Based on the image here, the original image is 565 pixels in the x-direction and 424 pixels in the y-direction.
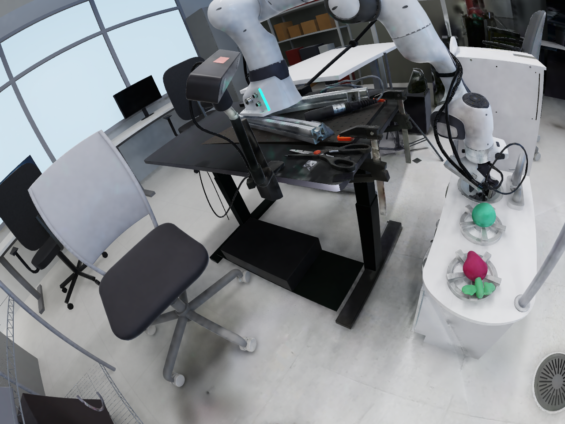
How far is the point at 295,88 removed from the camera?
73.4 centimetres

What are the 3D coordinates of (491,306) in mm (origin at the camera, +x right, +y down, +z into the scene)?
(448, 202, 393)

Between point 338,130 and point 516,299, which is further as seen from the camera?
point 338,130

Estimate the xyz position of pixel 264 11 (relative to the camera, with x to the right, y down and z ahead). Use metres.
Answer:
(-0.051, -0.569, 0.573)

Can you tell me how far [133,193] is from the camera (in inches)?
39.22

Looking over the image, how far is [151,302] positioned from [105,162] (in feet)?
2.068

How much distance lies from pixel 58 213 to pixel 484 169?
1515mm

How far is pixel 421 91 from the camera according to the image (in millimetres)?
1684

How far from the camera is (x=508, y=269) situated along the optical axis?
430 millimetres

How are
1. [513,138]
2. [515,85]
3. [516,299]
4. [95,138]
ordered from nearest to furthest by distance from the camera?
1. [516,299]
2. [515,85]
3. [513,138]
4. [95,138]

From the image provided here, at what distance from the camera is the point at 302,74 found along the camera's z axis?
4.243 feet

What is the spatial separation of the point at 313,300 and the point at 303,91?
88.1 cm

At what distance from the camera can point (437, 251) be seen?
554 millimetres

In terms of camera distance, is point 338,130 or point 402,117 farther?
point 402,117

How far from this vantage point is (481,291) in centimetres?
39.3

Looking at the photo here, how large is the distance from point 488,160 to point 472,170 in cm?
6.1

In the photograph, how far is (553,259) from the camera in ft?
0.825
